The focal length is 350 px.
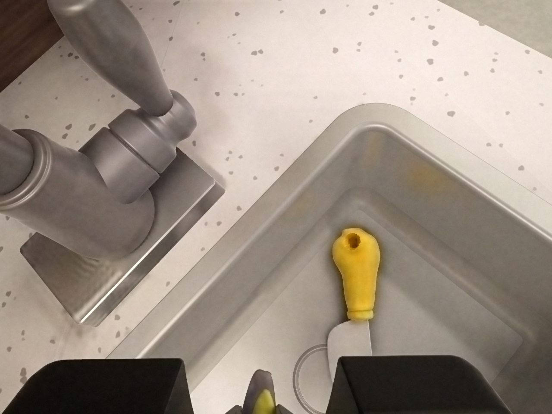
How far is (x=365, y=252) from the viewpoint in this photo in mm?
210

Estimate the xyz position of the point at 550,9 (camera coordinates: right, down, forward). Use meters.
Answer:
(0.686, -0.493, 0.873)

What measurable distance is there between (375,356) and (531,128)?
6.81 inches

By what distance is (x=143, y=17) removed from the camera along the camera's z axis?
0.225m

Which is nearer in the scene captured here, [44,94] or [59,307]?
[59,307]

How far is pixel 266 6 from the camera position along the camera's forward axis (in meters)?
0.214

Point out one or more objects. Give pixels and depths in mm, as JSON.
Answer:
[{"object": "tap lever", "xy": [137, 69], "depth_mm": 114}, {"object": "knife", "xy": [357, 261], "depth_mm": 210}]

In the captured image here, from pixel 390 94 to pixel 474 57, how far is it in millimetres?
48

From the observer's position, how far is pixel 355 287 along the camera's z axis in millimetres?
207

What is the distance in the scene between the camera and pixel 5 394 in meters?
0.165

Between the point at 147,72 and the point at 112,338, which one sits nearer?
the point at 147,72

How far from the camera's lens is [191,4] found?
22.3 centimetres

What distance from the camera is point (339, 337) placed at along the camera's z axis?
0.693 ft

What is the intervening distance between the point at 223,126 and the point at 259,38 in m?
0.061

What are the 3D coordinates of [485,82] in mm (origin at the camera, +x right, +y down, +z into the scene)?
(108, -64, 180)

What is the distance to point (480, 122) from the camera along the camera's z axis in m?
0.174

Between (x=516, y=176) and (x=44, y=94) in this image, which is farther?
(x=44, y=94)
